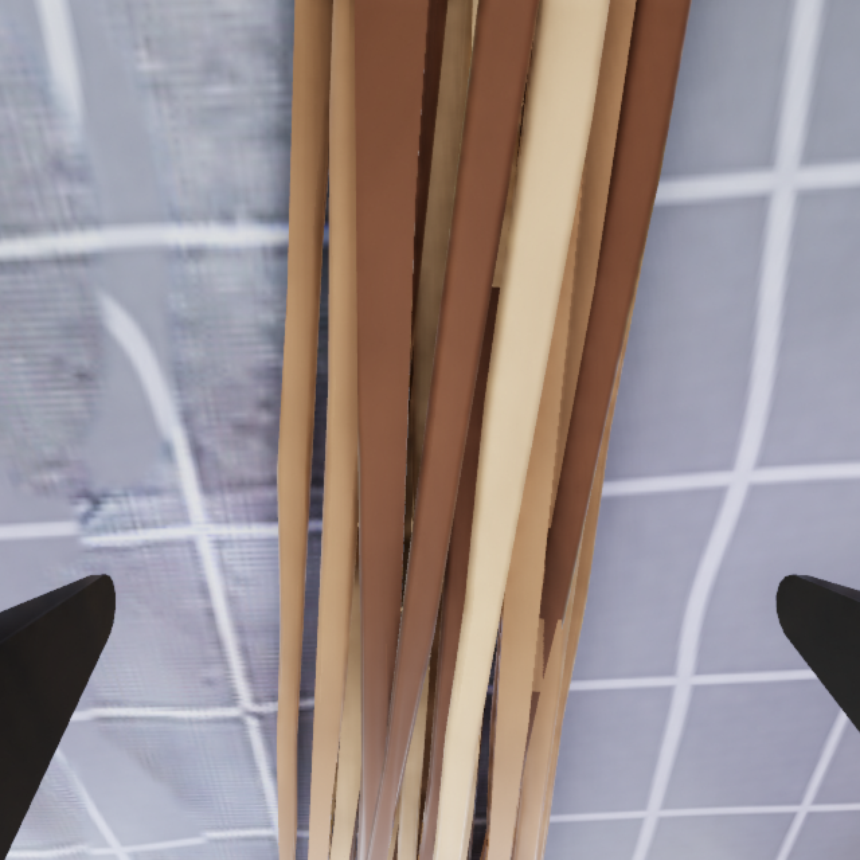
What planar move lines the claw up with the spot at pixel (341, 685), no forward motion? Answer: 1.4 cm left, 2.6 cm down
how far from the spot at pixel (328, 716) are the gripper tips right now Answer: ~4.4 cm
With respect to the gripper, is the spot at pixel (354, 586) located on the left or on the right? Answer: left
Tell me how far into the scene the spot at pixel (354, 586) sits, measured from the camera. Answer: ~11.0 cm
What's the along-axis gap between the gripper tips and the spot at pixel (341, 685)? Answer: ~1.9 cm
